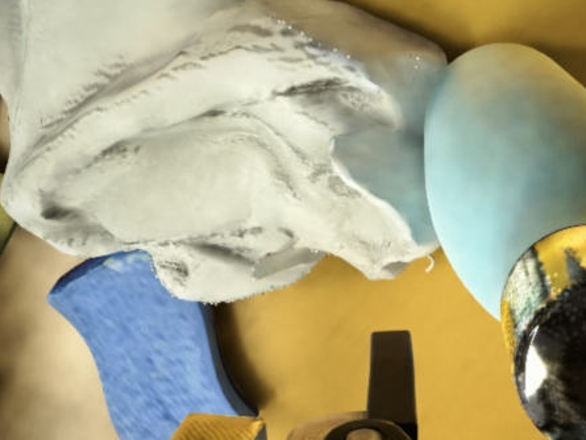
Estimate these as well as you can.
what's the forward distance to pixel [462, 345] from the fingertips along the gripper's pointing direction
26.2 centimeters
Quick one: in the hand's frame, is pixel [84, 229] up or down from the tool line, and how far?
down 3.9 centimeters
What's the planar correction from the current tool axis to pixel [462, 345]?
right 0.3 centimeters, down 10.7 centimeters
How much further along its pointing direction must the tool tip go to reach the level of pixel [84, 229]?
23.0 centimeters
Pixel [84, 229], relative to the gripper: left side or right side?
left
